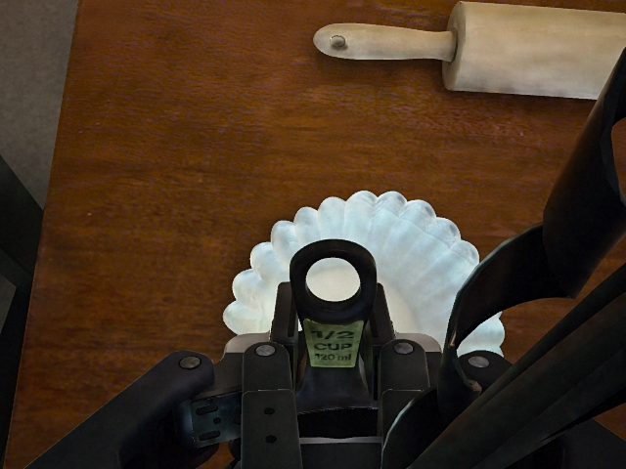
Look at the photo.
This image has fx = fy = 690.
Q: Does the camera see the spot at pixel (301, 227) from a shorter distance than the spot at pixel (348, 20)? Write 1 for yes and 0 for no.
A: 1
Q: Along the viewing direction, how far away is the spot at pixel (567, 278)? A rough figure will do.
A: 6 centimetres
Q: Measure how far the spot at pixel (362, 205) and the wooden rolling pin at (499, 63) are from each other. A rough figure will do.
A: 13 centimetres
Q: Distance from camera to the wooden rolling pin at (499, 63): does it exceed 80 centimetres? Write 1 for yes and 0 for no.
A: 0
